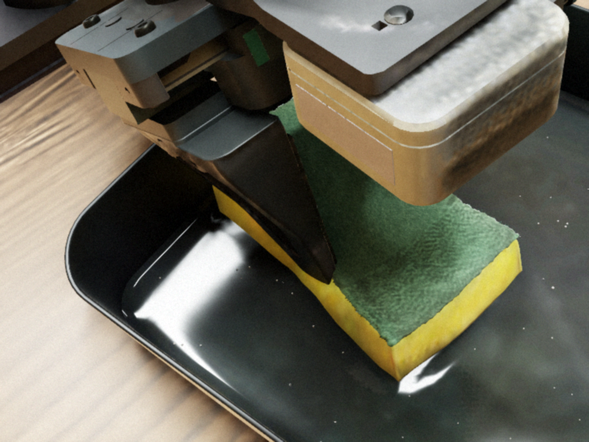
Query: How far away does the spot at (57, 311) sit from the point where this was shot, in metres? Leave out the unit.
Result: 0.269
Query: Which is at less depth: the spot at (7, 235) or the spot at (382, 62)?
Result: spot at (382, 62)
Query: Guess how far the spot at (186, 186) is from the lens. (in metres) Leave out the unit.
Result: 0.266
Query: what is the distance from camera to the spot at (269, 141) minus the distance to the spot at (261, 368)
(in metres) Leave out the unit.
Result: -0.056
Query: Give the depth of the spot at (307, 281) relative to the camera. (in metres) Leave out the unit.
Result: 0.250
